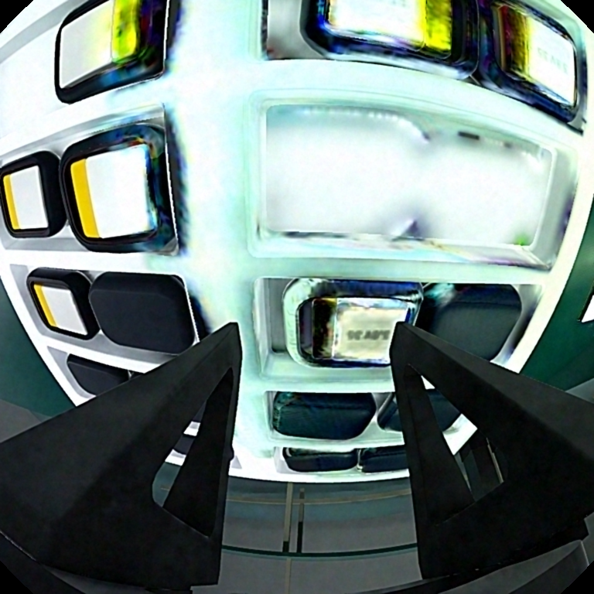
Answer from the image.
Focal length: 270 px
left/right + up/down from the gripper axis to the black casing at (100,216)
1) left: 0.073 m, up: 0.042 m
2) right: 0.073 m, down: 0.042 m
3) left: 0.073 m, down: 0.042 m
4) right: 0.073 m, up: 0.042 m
1
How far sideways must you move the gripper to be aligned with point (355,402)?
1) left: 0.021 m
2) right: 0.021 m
2
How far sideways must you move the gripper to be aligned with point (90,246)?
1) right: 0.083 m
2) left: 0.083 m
2
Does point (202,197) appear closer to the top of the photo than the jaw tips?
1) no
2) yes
2
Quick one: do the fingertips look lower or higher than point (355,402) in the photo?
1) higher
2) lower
1
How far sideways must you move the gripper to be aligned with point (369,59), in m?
right: 0.012 m
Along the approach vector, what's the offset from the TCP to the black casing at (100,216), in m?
0.008 m
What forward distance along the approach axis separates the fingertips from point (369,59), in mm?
6 mm
